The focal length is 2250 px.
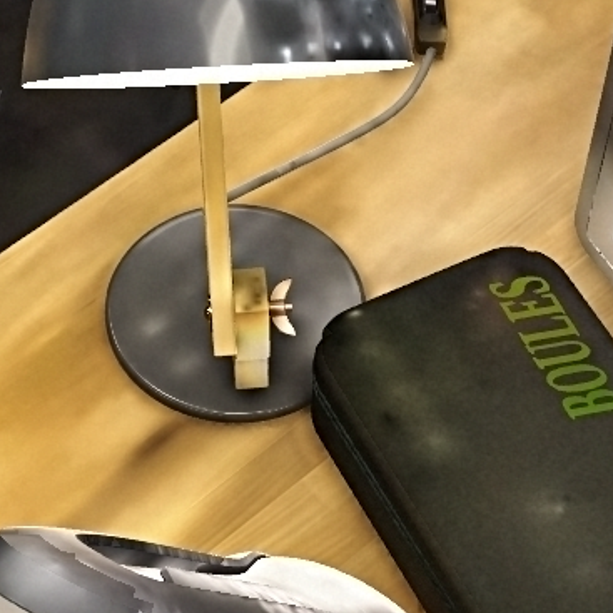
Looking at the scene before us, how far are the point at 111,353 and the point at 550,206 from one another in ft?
0.931

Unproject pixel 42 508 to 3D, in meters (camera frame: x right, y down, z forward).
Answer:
(-0.144, 0.110, 1.229)

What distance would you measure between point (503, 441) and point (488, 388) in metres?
0.034

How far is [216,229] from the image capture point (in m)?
1.195

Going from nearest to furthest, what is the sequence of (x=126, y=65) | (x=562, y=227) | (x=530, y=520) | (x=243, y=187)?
(x=126, y=65) → (x=530, y=520) → (x=243, y=187) → (x=562, y=227)

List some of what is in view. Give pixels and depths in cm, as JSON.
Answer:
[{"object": "desk lamp cable", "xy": [281, 171], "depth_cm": 131.3}]

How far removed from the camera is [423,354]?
1204 mm

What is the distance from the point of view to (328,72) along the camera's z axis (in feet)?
3.089

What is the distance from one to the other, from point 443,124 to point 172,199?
0.178 metres

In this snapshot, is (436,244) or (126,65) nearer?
(126,65)

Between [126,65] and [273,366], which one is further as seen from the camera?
[273,366]

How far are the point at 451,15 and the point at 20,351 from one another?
1.221 ft

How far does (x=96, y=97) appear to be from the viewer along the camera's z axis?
2.367 meters

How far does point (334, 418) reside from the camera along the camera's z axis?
1207 millimetres

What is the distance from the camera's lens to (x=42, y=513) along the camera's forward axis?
4.027ft

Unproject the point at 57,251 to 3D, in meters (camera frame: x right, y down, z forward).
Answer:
(-0.147, -0.033, 1.330)

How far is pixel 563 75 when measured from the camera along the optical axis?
56.11 inches

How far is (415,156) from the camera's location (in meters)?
1.383
